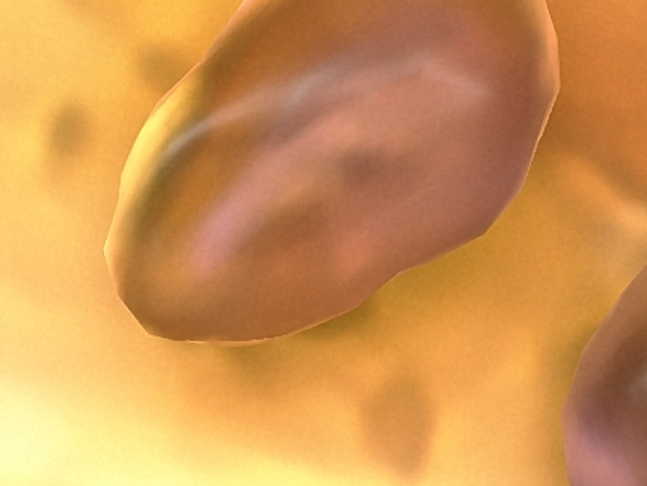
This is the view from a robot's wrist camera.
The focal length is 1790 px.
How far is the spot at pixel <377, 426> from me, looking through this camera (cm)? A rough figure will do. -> 20 centimeters
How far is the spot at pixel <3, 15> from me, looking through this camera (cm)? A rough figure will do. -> 22 centimeters
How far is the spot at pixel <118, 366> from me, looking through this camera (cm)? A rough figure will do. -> 20 centimeters
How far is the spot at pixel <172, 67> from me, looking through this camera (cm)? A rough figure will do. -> 22 centimeters
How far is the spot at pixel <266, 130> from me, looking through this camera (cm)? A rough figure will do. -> 18 centimeters
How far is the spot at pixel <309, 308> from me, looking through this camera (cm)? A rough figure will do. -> 19 centimeters
